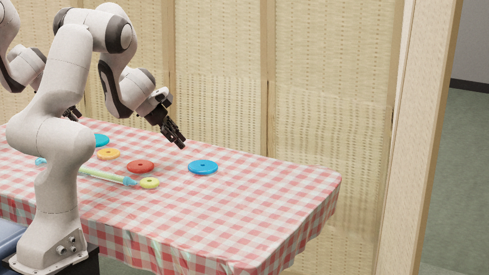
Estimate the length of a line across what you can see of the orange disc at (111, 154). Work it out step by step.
Actual size ≈ 8.8 cm
Endpoints: (96, 154), (120, 154)
Size in pixels = 120 − 96 = 24 px
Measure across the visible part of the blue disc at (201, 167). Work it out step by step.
Actual size ≈ 10.6 cm
Endpoints: (188, 167), (217, 167)
Size in pixels = 217 − 188 = 29 px
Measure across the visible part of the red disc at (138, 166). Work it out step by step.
Actual size ≈ 9.8 cm
Endpoints: (126, 166), (154, 166)
Size in pixels = 154 − 126 = 28 px
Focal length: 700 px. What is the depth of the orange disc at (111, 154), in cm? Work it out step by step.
Distance from the camera = focal length × actual size / size in pixels = 700 × 8.8 / 24 = 256.7 cm
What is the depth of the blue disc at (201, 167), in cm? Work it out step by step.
Distance from the camera = focal length × actual size / size in pixels = 700 × 10.6 / 29 = 255.9 cm
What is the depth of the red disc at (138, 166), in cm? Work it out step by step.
Distance from the camera = focal length × actual size / size in pixels = 700 × 9.8 / 28 = 245.0 cm
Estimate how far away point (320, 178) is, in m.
2.430
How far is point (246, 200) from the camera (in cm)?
227.4
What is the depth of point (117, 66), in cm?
206.9
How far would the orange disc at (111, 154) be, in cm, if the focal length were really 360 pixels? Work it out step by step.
Distance from the camera = focal length × actual size / size in pixels = 360 × 8.8 / 24 = 132.0 cm
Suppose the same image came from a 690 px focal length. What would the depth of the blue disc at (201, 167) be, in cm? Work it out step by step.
Distance from the camera = focal length × actual size / size in pixels = 690 × 10.6 / 29 = 252.2 cm
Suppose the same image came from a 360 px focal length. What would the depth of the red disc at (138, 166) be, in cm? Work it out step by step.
Distance from the camera = focal length × actual size / size in pixels = 360 × 9.8 / 28 = 126.0 cm
